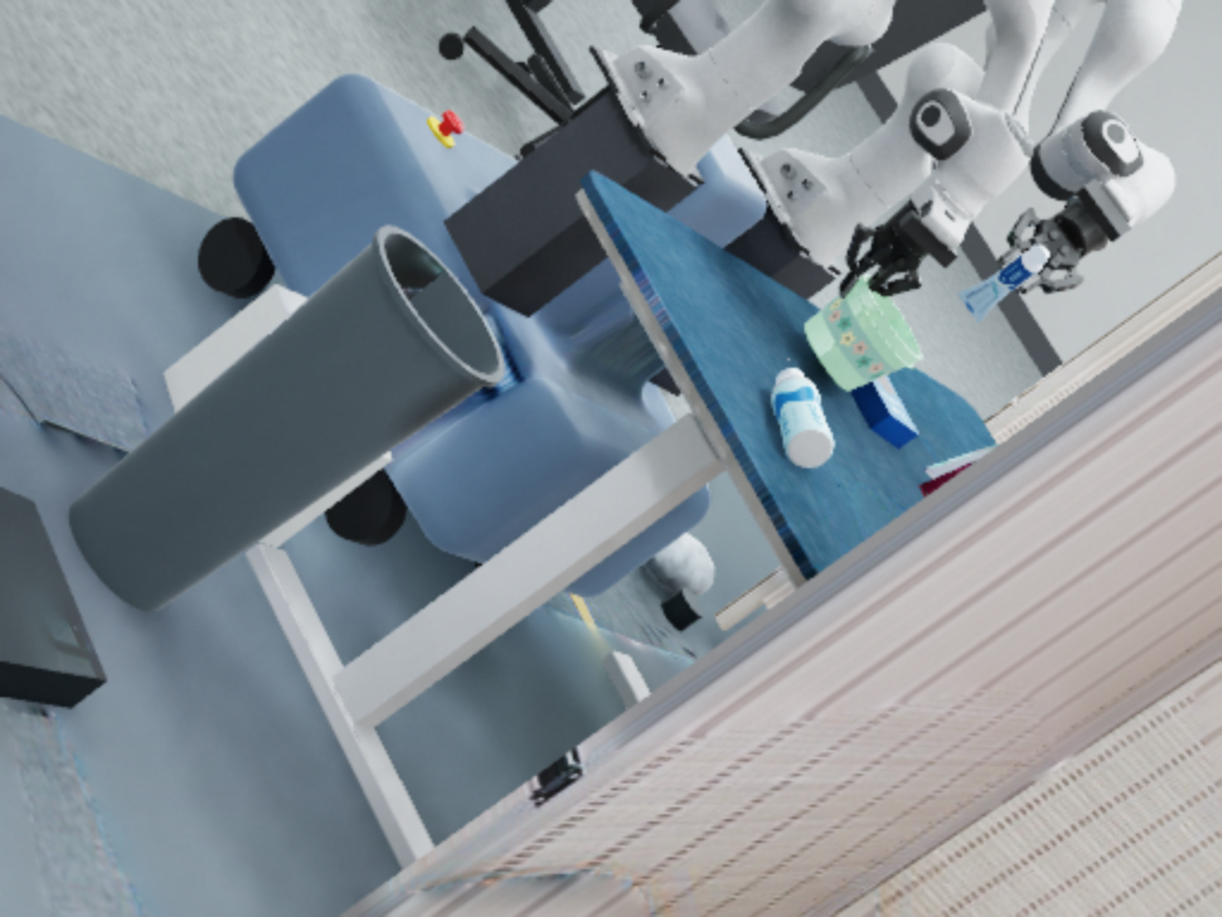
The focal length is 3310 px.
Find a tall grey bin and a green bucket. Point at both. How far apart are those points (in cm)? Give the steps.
Tall grey bin: at (287, 416), depth ≈ 412.3 cm
Green bucket: at (881, 347), depth ≈ 470.8 cm
Offset in the image plane ≈ 79.5 cm
Depth offset = 470.8 - 412.3 = 58.5 cm
Straight-line distance = sqrt(offset in the image plane^2 + depth offset^2) = sqrt(79.5^2 + 58.5^2) = 98.7 cm
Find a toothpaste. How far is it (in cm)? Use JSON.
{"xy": [979, 297], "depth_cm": 485.6}
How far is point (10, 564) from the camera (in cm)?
391.8
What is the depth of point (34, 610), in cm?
389.7
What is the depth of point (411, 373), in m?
4.084
